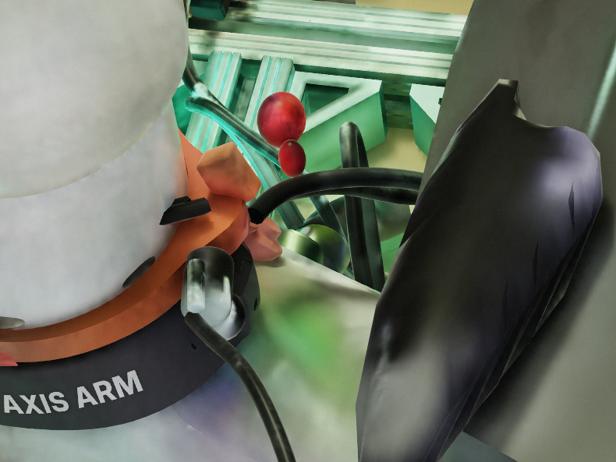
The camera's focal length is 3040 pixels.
Q: Estimate the distance that separates pixel (599, 155) and pixel (553, 216). (in cm)
A: 3.4
Q: What's the as-the-crow-flies distance from pixel (594, 90) to pixel (71, 178) (cm)?
A: 26.5
Q: the camera and pixel (221, 64) less than 70 centimeters apart?
A: nope
